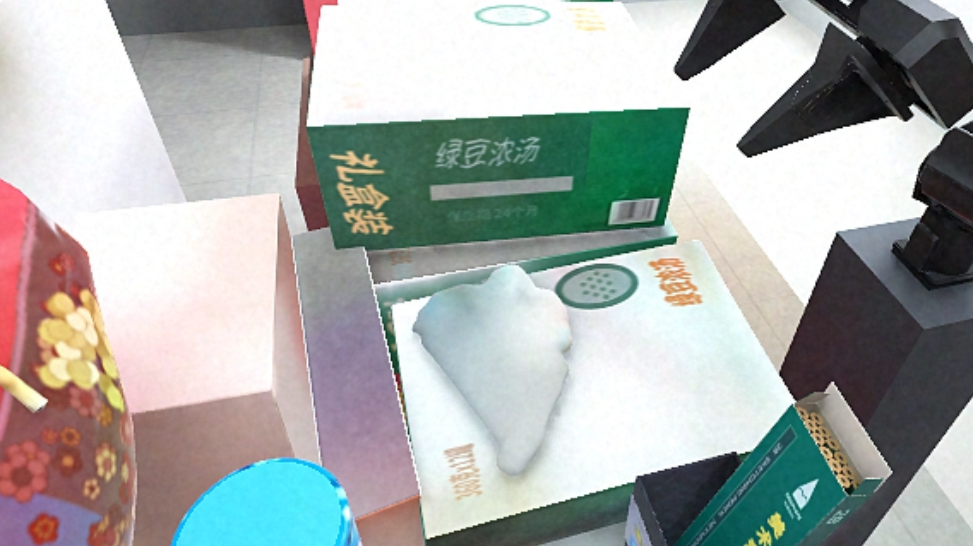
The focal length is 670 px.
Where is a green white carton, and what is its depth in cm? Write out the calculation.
Position in the image: (425, 79)
Edge pixels: (306, 129), (686, 122)
Apparent size = √((686 - 306)² + (129 - 122)²) = 380 px
Physical size ≈ 28.7 cm
Distance from the camera = focal length × physical size / apparent size = 670 × 28.7 / 380 = 50.6 cm
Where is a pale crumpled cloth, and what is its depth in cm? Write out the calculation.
Position in the image: (497, 348)
Edge pixels: (460, 394), (568, 326)
Apparent size = √((568 - 460)² + (394 - 326)²) = 128 px
Physical size ≈ 9.1 cm
Distance from the camera = focal length × physical size / apparent size = 670 × 9.1 / 128 = 47.6 cm
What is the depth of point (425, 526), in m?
0.397
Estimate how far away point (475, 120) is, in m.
0.496
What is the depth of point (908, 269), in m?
0.674
